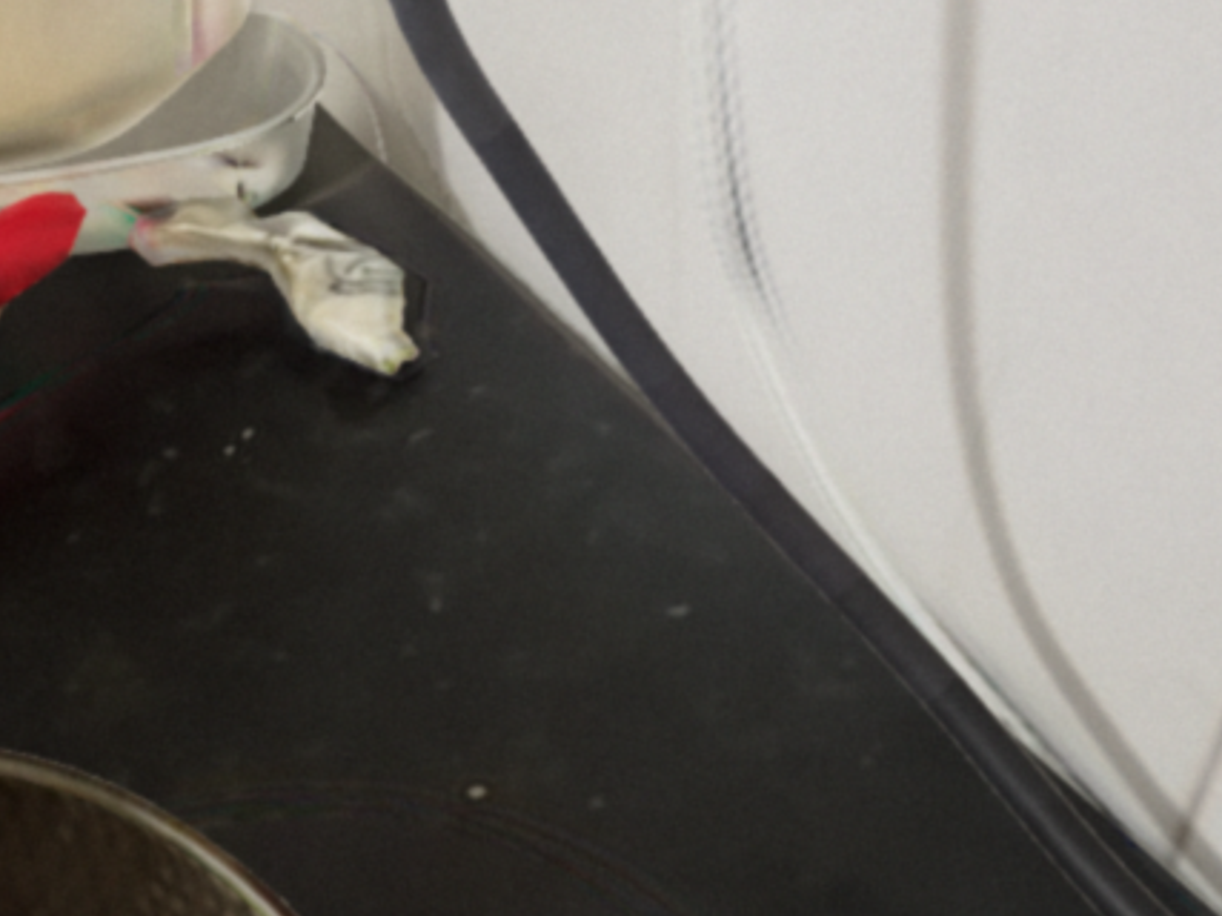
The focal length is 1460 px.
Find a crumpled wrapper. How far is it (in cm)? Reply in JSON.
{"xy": [356, 310], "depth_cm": 55.5}
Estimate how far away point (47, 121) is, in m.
0.564
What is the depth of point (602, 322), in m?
0.342
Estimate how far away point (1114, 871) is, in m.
0.336
